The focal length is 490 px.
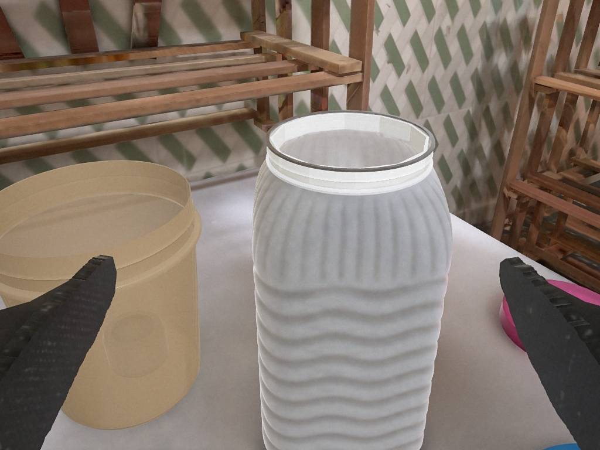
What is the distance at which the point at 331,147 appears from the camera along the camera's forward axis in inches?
11.99

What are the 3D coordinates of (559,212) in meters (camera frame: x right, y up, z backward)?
(0.657, 0.032, -1.244)

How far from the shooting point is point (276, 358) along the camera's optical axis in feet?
0.859

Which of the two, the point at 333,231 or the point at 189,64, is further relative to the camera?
the point at 189,64

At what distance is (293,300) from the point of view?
0.784 ft

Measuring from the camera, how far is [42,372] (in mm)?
93

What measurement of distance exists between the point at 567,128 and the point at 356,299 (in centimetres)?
105.6

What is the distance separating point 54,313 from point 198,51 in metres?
0.726

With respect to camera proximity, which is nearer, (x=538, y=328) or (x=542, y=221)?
(x=538, y=328)

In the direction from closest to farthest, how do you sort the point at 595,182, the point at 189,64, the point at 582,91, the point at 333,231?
the point at 333,231 < the point at 189,64 < the point at 582,91 < the point at 595,182

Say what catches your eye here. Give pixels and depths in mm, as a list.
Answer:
- white ribbed jar [370, 323]: 246 mm
- wooden shelf rack [324, 64]: 586 mm

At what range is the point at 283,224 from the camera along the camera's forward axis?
227 millimetres

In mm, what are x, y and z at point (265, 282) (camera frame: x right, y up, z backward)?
(-17, -28, -241)

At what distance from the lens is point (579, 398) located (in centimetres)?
9.1

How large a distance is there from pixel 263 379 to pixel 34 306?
19.2cm

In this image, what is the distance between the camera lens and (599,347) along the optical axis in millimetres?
88

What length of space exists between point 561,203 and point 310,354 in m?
0.878

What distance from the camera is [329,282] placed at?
0.233 m
